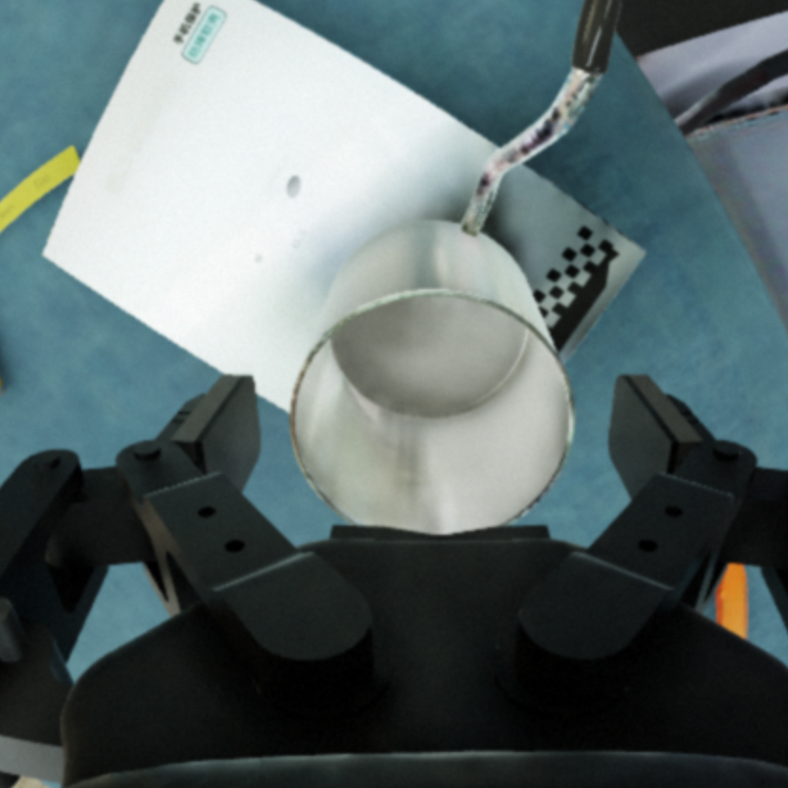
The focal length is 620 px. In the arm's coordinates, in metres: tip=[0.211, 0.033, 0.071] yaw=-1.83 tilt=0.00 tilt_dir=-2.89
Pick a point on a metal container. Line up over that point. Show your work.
Metal container: at (399, 403)
Where the gripper would land: (432, 325)
Error right in the image: about -0.012 m
Error up in the image: about -0.029 m
Image right, in the arm's axes = (cos(yaw), sin(yaw)) = (cos(-1.83), sin(-1.83)) = (-0.256, -0.967)
Image up, in the arm's axes = (-sin(yaw), cos(yaw)) = (0.967, -0.256)
Move = error right * image right + error up * image up = -0.012 * (-0.256, -0.967) + (-0.029) * (0.967, -0.256) = (-0.025, 0.019) m
New position = tip + move = (0.211, 0.033) + (-0.025, 0.019) = (0.186, 0.052) m
Length of the move = sqrt((-0.025)^2 + 0.019^2) = 0.031 m
Already lined up (within 0.02 m)? 0.031 >= 0.02, so no
